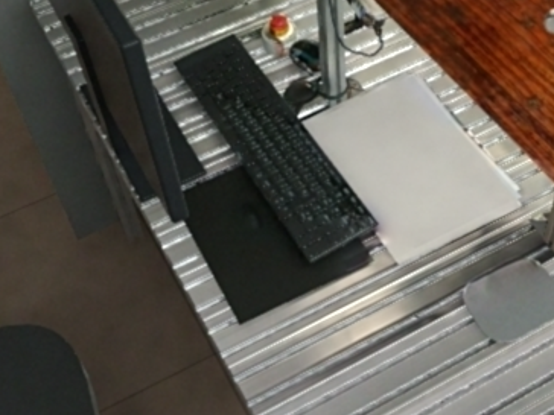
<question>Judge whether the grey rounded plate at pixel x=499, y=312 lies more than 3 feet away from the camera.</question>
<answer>Yes.</answer>
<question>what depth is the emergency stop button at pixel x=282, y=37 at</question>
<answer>5.1 feet.</answer>
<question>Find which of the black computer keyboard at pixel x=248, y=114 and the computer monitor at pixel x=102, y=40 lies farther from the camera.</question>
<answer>The black computer keyboard.</answer>
